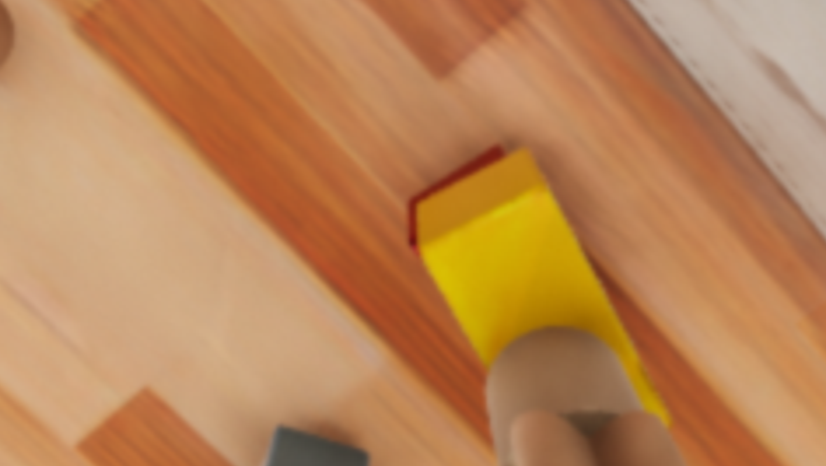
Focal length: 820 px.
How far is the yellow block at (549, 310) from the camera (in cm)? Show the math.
Real span ≈ 2.8 cm
Opposite edges: (476, 350), (601, 283)
Span in pixels = √((601 - 476)² + (350 - 283)²) = 142 px
Depth = focal length × real span / span in pixels = 820 × 2.8 / 142 = 16.2 cm
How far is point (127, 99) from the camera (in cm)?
21.4
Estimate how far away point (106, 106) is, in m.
0.215
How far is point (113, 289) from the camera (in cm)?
22.7
